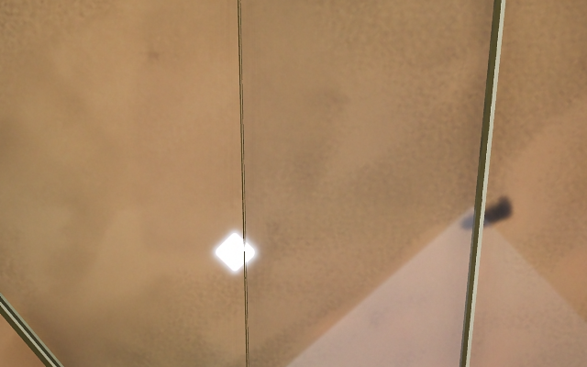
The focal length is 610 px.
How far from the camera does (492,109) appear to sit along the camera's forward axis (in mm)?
126

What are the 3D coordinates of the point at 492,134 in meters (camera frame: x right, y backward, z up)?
(0.042, -0.127, 0.010)

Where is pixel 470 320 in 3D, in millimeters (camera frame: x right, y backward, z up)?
(40, -138, -31)

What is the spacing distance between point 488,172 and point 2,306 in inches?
4.74

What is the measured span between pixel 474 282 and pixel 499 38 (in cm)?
5.3

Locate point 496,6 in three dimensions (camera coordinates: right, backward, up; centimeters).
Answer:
(4.0, -12.1, 3.5)

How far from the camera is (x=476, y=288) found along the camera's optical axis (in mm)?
136

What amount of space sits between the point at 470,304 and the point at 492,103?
1.78 inches

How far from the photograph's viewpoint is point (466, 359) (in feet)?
0.460

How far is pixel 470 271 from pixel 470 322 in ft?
0.045

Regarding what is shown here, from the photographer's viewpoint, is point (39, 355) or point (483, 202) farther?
point (39, 355)

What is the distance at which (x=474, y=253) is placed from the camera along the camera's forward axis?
0.439 ft

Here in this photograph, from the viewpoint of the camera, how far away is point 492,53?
12.3cm

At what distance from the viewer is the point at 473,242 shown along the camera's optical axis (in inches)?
5.24

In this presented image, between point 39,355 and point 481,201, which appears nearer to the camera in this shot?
point 481,201

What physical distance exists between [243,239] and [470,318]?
2.15 inches

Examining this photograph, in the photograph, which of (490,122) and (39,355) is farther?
(39,355)

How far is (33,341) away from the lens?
152mm

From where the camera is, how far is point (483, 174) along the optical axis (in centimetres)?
12.9

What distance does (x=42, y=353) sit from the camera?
15.3 cm
